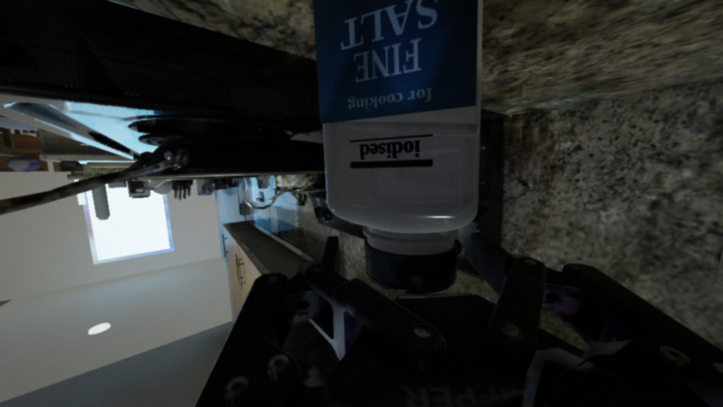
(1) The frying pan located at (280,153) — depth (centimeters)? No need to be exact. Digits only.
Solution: 25
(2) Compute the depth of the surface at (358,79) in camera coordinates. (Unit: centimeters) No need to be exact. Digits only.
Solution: 11
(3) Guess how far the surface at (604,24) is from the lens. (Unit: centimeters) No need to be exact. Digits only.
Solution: 18
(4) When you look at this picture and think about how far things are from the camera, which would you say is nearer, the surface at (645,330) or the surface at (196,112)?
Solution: surface at (645,330)
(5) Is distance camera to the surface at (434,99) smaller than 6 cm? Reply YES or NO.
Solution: NO.
